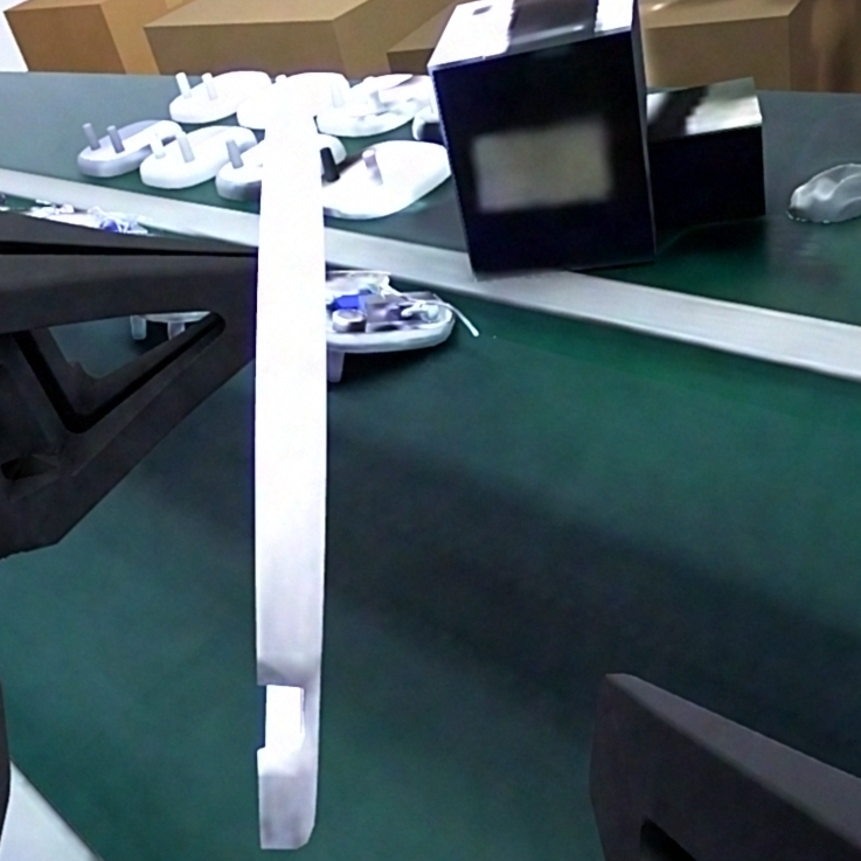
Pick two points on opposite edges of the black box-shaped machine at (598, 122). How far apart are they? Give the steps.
Physical span: about 20.5 cm
Endpoints: (447, 155), (755, 89)
Apparent span = sqrt((755 - 447)^2 + (155 - 89)^2) = 315 px
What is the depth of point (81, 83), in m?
1.501
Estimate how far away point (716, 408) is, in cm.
54.1
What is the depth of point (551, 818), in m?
0.382
